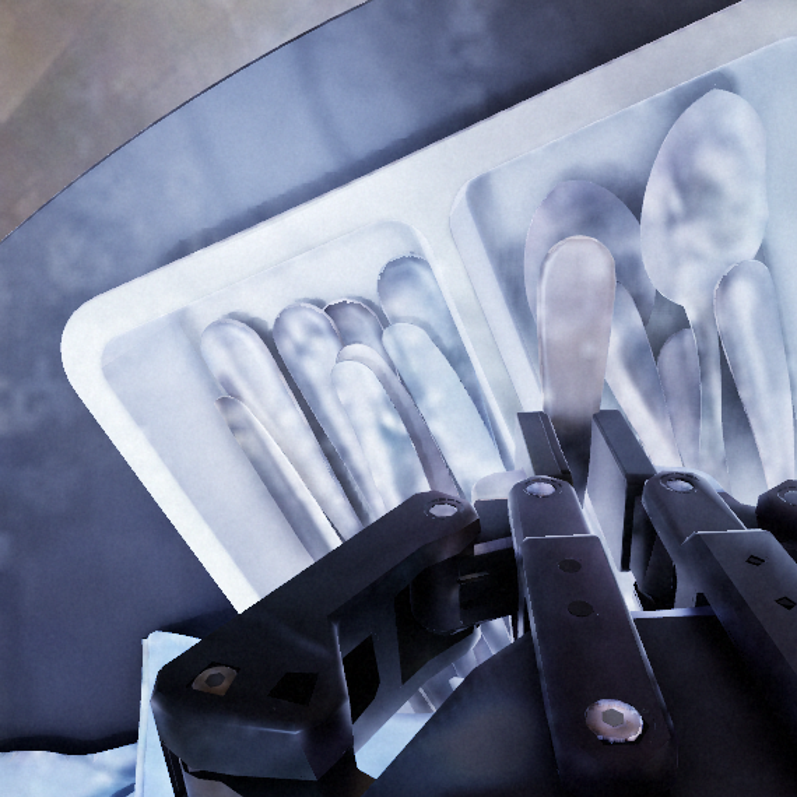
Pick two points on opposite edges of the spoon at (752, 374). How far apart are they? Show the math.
Physical size: about 1.7 cm
Endpoints: (734, 378), (786, 369)
Size in the image = sqrt((786 - 734)^2 + (378 - 369)^2) = 53 px
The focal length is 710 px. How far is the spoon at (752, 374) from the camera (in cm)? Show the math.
Distance from the camera = focal length * physical size / size in the image = 710 * 1.7 / 53 = 22.8 cm
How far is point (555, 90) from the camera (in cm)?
14.8
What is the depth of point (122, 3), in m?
0.794
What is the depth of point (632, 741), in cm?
6.8
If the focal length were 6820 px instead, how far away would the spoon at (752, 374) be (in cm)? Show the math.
Distance from the camera = focal length * physical size / size in the image = 6820 * 1.7 / 53 = 218.8 cm
